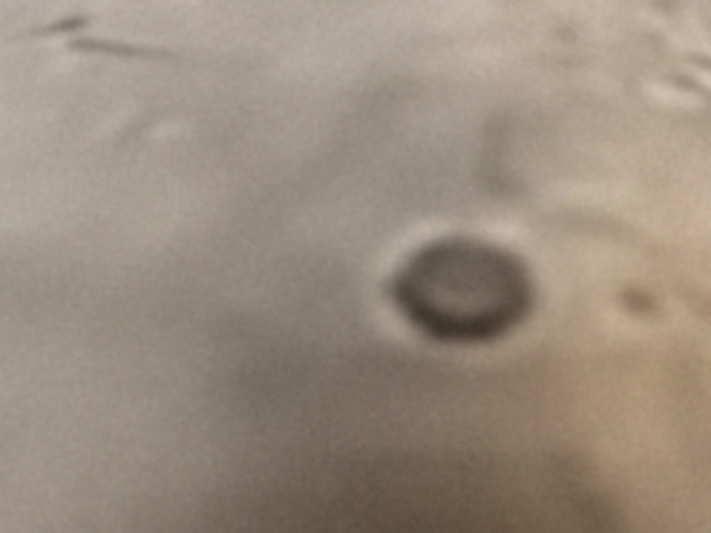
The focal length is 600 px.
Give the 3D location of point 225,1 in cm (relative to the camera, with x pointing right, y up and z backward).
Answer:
(-1.1, 2.5, -6.2)

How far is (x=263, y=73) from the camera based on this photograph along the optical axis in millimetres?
53

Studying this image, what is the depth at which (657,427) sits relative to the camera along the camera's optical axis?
1.12 inches

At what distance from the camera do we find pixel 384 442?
3.1 centimetres

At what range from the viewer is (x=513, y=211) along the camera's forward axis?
0.04m

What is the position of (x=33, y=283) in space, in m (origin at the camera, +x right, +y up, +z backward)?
(-0.019, -0.001, -0.042)

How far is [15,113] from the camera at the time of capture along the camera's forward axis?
0.05 meters

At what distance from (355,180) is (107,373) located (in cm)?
1.9

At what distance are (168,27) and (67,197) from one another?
22mm

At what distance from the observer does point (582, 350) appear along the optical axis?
0.03 m

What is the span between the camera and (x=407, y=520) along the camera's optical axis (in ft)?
0.09

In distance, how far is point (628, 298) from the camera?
33 millimetres

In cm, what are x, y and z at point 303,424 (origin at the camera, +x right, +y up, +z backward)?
(-0.2, -0.8, -3.3)

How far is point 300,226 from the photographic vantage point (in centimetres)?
4.2
